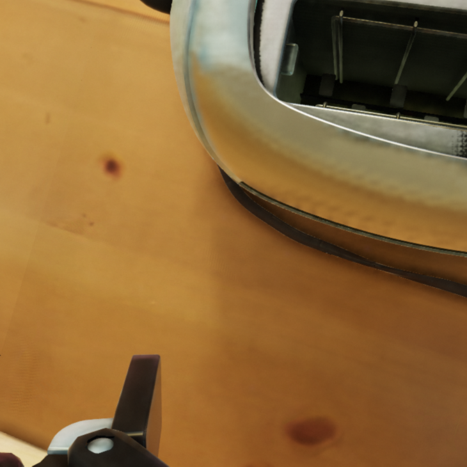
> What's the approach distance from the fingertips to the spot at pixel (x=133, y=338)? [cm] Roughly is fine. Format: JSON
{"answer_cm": 22}
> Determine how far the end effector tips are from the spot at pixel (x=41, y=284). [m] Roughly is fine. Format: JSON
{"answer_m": 0.30}
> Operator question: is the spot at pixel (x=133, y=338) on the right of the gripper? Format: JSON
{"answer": false}
